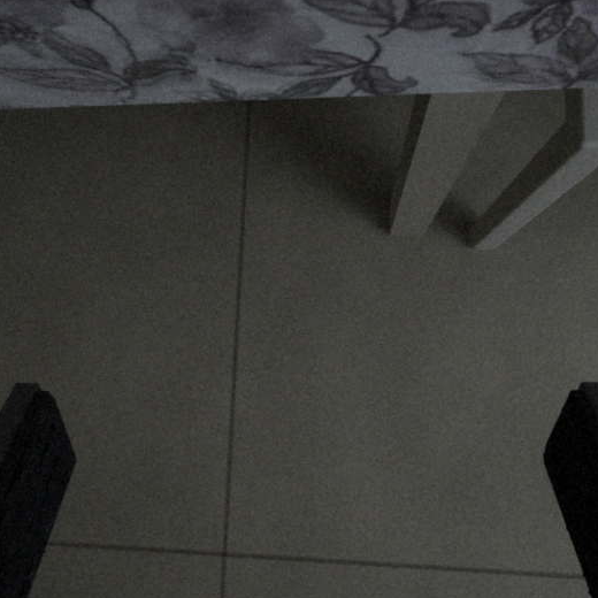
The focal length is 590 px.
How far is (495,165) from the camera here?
34.45 inches

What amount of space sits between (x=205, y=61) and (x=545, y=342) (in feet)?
2.355

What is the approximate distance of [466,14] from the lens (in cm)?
23.0

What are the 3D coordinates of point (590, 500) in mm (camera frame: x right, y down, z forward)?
(50, 34, 102)

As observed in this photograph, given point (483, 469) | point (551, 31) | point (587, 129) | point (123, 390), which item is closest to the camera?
point (551, 31)

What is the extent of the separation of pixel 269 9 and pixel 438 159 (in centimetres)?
34.4

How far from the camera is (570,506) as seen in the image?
0.109 m

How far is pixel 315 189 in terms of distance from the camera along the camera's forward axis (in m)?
0.896

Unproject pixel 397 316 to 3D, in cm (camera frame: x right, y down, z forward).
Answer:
(14.4, 2.6, 86.5)

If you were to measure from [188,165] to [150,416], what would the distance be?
0.386m

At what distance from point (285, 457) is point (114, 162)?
52.2cm

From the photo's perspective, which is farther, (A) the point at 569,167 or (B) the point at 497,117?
(B) the point at 497,117

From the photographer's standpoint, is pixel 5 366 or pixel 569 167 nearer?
pixel 569 167

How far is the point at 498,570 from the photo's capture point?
81.8 cm

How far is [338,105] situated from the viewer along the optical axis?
0.906 metres

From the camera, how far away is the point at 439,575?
82.4 cm

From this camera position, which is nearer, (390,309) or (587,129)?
(587,129)

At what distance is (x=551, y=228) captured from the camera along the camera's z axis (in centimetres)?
85.8

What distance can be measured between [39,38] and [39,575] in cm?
84.4

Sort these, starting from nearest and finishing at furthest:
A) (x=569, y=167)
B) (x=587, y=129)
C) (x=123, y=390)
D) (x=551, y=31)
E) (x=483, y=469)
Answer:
(x=551, y=31) < (x=587, y=129) < (x=569, y=167) < (x=483, y=469) < (x=123, y=390)

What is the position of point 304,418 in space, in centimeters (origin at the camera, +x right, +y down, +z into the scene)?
(0.8, 17.1, 86.2)

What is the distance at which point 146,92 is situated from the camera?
0.983 ft

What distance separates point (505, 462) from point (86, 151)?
0.783m
